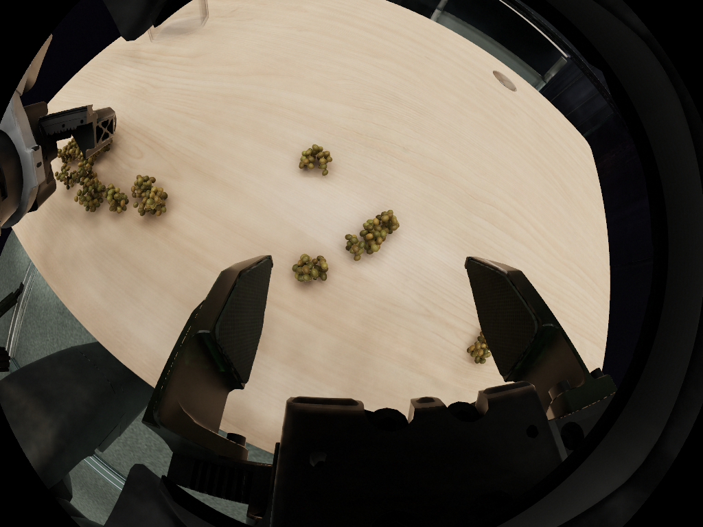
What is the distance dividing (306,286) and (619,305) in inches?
54.98

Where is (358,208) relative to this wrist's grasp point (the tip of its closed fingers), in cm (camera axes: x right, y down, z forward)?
(-0.5, -3.5, 6.0)

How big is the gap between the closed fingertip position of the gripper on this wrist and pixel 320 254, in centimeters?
5.5

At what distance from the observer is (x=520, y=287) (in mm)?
69

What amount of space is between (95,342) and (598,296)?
59.7cm

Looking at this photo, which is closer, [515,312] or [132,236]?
[515,312]

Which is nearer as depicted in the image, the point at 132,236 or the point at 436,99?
the point at 132,236

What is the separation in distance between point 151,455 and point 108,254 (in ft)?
2.912

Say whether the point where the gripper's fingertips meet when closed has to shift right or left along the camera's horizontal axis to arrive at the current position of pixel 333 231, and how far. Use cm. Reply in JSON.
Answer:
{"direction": "left", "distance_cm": 2.0}

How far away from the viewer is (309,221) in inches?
6.25

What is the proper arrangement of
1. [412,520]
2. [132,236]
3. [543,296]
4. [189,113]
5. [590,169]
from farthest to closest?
[590,169] > [543,296] > [189,113] > [132,236] > [412,520]

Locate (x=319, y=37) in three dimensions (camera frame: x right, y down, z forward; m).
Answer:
(-0.036, -0.255, 0.215)

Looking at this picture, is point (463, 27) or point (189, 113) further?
point (463, 27)

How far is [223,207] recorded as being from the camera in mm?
148

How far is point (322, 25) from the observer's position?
0.224m

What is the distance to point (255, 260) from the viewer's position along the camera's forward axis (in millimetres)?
93

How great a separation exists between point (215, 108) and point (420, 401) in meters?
0.229

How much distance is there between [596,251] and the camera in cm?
24.1

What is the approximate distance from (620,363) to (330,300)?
1299 millimetres

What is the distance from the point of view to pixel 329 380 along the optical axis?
13.8 cm

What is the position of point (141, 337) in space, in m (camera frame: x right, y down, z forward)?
(-0.126, 0.045, 0.117)

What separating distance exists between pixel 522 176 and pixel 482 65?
223 mm

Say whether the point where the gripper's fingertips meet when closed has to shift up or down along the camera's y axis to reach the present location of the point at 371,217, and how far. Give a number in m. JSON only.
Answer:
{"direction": "up", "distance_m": 0.030}

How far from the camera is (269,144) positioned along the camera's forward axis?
0.544 feet

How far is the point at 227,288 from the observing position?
6.9 cm

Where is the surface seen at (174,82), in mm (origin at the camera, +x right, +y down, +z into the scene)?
(-166, -169, 162)

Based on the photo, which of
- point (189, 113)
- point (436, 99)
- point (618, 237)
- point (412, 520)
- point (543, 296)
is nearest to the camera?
point (412, 520)
